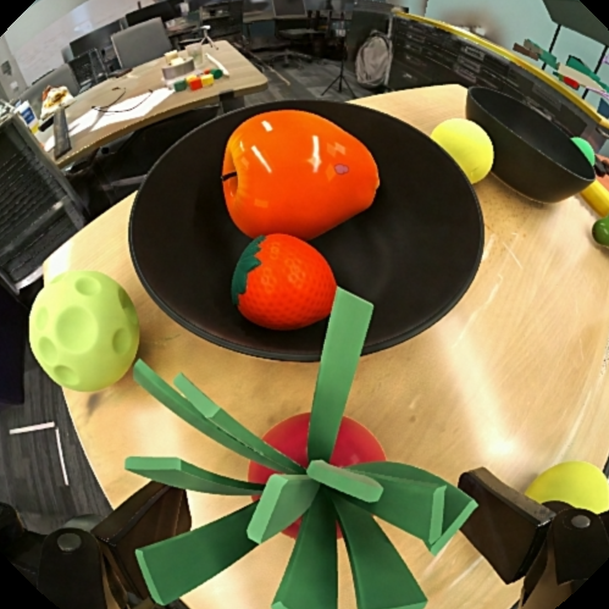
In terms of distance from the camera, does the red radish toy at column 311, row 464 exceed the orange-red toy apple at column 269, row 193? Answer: no
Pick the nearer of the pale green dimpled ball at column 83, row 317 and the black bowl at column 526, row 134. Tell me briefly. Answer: the pale green dimpled ball
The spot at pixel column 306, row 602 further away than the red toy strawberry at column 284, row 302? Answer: no
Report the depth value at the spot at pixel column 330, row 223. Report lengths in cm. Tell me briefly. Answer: About 13.9 cm from the camera.
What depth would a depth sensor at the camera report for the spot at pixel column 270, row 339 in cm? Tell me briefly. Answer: Estimated at 13.0 cm.
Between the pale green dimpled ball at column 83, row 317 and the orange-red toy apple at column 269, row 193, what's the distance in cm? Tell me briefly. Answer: Best guess: 10.1 cm.
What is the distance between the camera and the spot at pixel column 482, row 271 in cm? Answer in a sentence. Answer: That's 16.8 cm.
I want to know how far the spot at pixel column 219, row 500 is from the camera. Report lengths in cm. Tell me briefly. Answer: Roughly 11.1 cm from the viewpoint.
